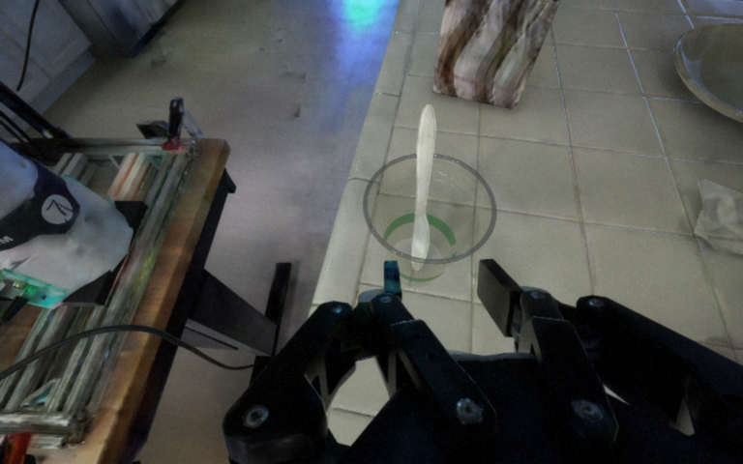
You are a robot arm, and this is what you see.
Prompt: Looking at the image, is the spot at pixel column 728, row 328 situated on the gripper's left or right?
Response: right

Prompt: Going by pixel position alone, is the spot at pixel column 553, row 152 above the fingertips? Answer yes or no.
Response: Yes.

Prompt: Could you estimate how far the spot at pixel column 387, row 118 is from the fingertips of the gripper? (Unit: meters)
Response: 0.313

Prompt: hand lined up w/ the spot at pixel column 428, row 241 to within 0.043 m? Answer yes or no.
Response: Yes.

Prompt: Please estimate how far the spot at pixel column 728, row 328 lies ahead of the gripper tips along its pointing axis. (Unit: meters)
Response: 0.091

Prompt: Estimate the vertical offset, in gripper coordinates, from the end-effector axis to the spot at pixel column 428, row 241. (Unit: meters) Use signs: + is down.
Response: 0.024

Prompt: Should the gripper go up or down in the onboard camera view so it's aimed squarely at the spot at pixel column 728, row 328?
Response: down

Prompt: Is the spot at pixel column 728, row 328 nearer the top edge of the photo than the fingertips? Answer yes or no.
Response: No.

